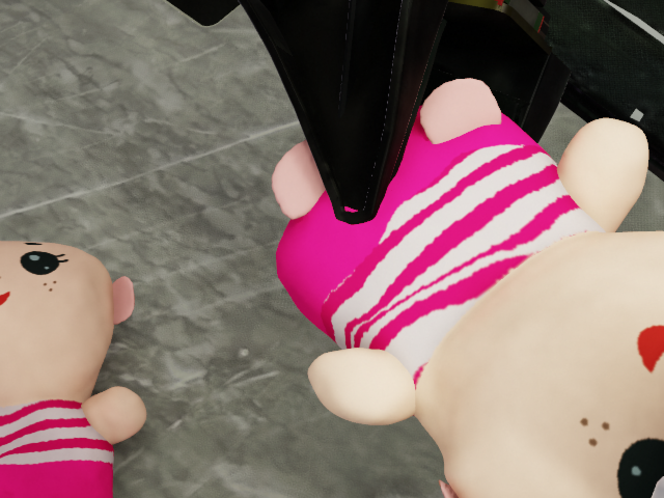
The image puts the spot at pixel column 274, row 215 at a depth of 0.858 metres.
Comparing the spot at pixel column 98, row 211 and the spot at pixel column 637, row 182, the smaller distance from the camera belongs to the spot at pixel column 637, row 182.
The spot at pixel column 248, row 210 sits 0.860 metres from the camera.
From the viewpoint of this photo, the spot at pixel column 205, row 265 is 0.841 metres away.
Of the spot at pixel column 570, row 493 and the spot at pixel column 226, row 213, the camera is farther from the spot at pixel column 226, row 213.
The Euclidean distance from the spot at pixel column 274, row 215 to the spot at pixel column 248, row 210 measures 0.016 metres.
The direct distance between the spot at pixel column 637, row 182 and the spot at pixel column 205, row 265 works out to 0.435 metres.
